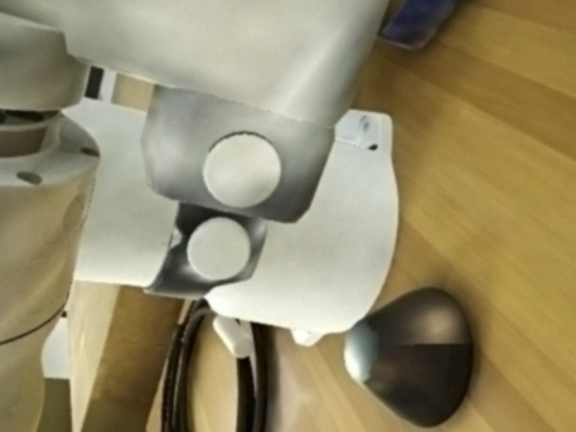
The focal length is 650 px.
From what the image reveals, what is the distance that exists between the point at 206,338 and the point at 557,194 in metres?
0.504

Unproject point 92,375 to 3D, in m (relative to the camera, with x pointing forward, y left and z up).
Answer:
(0.936, 0.276, -0.228)

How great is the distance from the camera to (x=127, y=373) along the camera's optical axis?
929 millimetres

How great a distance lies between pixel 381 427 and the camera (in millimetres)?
401

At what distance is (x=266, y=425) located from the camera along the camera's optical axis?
1.814 ft

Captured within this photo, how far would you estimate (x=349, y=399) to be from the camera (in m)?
0.440

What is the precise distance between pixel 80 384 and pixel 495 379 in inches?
33.06

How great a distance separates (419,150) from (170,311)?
0.568 metres

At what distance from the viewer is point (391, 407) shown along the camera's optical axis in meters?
0.352

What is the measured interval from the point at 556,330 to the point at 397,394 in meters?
0.091

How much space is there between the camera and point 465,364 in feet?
1.086

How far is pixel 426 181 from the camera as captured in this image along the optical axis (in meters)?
0.403

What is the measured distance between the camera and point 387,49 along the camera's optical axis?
18.72 inches

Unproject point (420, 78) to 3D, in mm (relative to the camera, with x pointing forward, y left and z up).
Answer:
(430, -87, 90)

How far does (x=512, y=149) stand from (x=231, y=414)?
407 millimetres

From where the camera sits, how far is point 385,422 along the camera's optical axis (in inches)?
15.69

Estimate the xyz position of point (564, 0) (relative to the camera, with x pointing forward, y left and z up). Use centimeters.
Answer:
(32.4, -13.8, 10.7)
